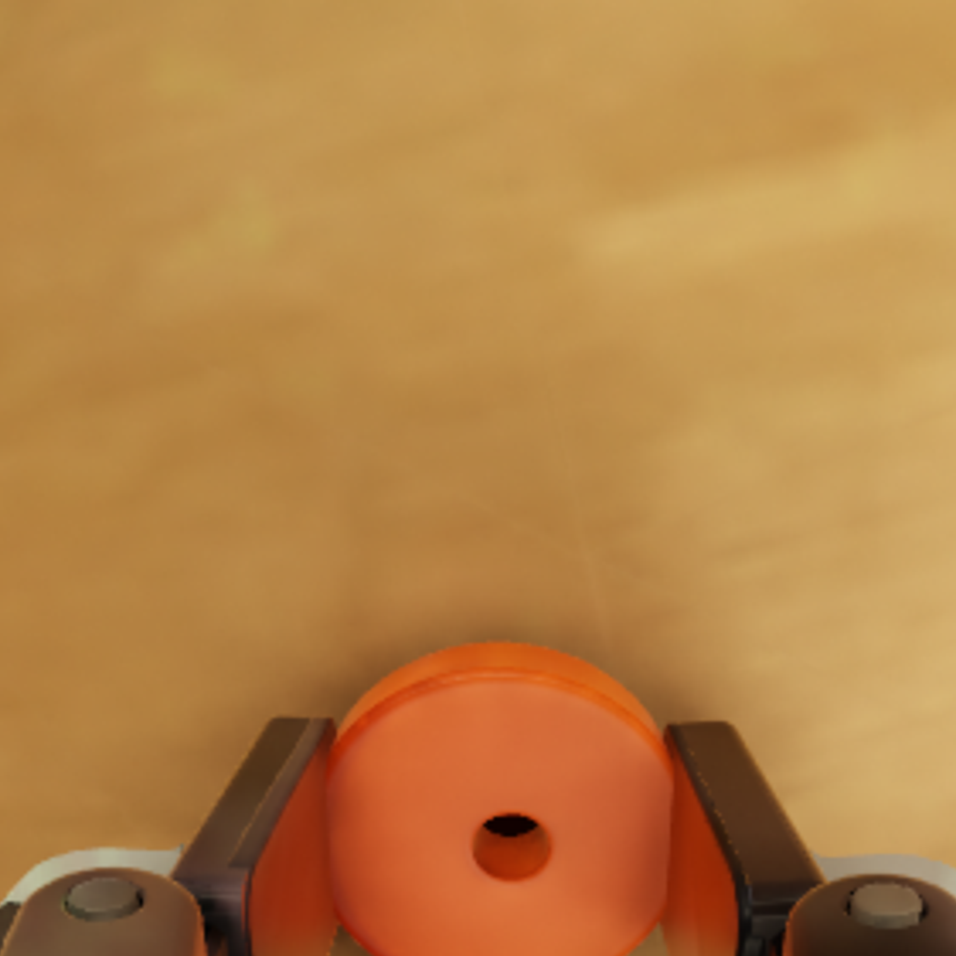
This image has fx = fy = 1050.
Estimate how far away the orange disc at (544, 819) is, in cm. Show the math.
Real size ≈ 3.2 cm
Opposite edges: (327, 819), (669, 819)
Size in the image = 669 - 327 = 342 px
Distance = focal length × real size / size in the image = 1050 × 3.2 / 342 = 9.8 cm
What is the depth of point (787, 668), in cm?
10.5
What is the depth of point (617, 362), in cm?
10.3
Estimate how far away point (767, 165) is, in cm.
10.1
